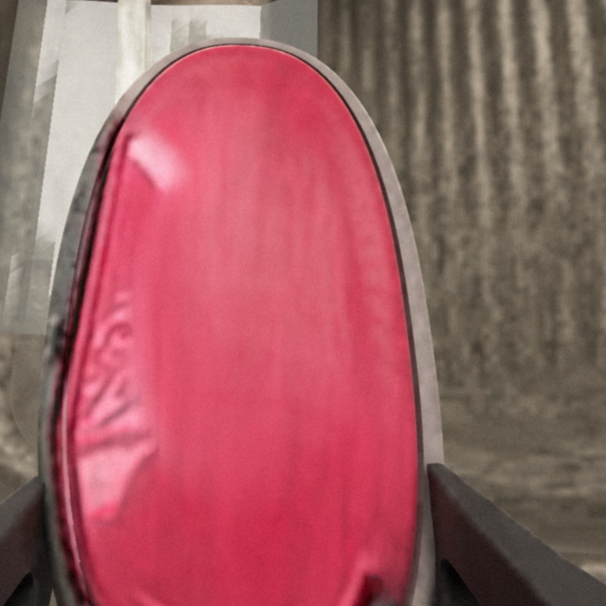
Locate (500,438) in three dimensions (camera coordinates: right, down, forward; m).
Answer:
(0.097, 0.067, 0.339)

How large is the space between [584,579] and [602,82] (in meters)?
0.34

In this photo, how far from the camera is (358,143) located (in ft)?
0.43

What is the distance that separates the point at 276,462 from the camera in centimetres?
10.0

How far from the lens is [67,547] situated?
0.319 feet

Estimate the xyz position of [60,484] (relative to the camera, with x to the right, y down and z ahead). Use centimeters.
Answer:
(-3.7, 2.8, 10.1)

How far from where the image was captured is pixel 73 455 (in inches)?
3.99

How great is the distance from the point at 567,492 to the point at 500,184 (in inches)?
6.58

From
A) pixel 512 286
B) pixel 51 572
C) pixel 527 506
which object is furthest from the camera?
pixel 512 286

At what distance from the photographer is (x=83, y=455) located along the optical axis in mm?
101

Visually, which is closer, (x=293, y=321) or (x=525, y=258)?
(x=293, y=321)

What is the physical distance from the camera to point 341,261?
4.61 inches

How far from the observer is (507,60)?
0.39 m

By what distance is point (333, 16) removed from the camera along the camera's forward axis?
0.49 meters

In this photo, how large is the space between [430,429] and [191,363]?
4.1 cm

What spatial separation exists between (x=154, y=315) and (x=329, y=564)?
0.05m

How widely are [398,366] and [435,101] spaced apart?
1.112 ft

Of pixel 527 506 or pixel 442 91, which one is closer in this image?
pixel 527 506

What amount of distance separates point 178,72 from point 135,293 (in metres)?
0.05

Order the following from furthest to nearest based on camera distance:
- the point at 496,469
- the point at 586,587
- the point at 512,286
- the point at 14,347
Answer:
the point at 14,347, the point at 512,286, the point at 496,469, the point at 586,587

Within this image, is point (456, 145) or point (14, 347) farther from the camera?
point (14, 347)

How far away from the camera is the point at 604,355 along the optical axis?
1.061 feet

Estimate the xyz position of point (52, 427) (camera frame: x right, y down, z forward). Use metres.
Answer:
(-0.040, 0.020, 0.104)
